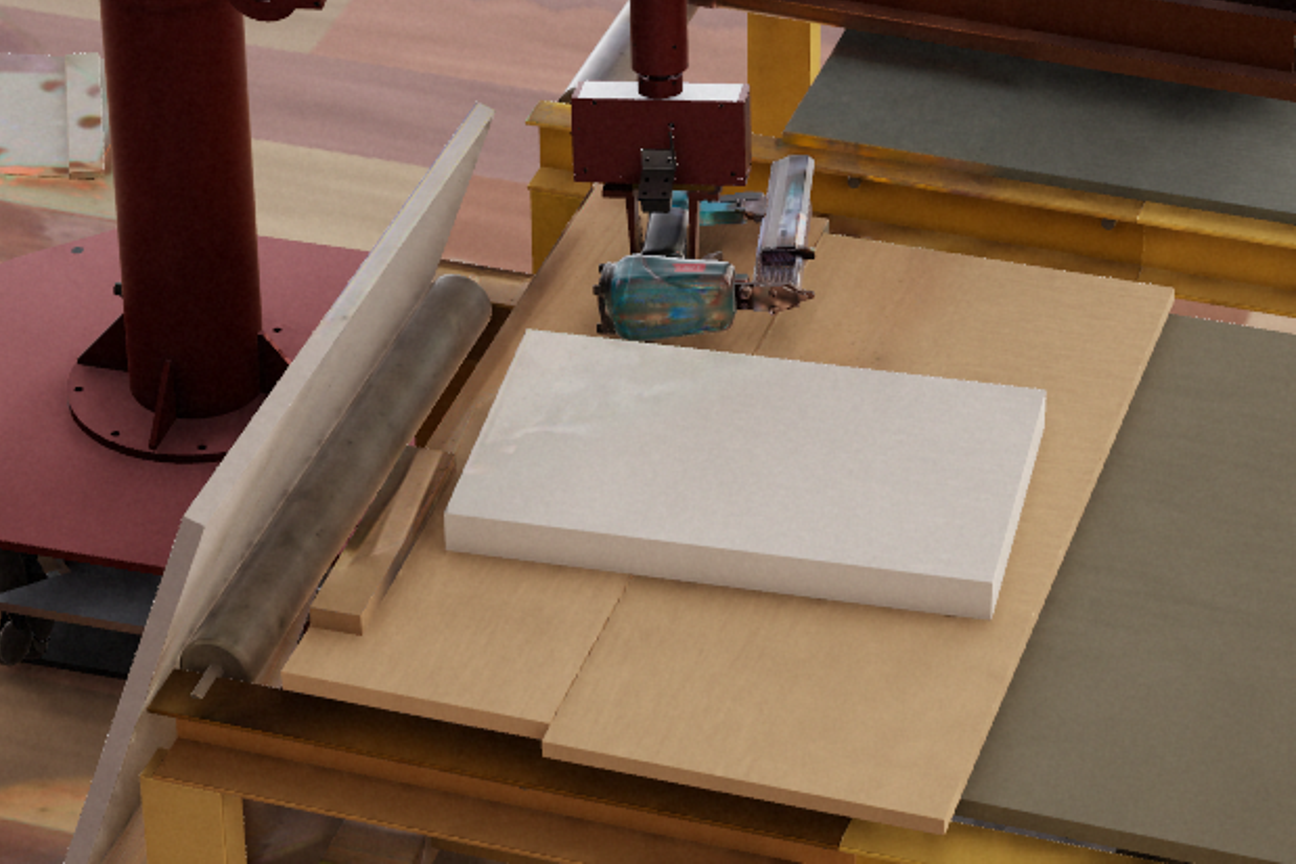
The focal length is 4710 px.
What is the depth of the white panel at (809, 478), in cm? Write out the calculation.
Physical size ~ 42.5 cm
Endpoints: (479, 436), (1023, 506)
Size in the image = sqrt((1023 - 479)**2 + (506 - 436)**2) = 548 px
Distance from the camera = focal length * physical size / size in the image = 4710 * 42.5 / 548 = 365.3 cm
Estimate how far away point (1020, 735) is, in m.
3.407
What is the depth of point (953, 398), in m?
3.684
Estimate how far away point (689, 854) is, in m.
3.450
